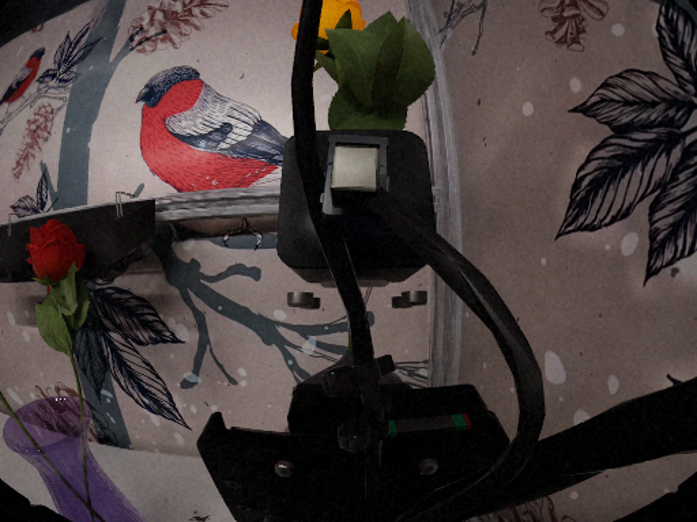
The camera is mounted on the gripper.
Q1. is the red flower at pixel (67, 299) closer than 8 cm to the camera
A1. no

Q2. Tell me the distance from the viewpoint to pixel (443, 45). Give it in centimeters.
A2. 36.7 cm

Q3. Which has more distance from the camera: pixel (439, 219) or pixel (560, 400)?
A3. pixel (439, 219)

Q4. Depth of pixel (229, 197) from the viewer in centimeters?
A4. 34.8 cm

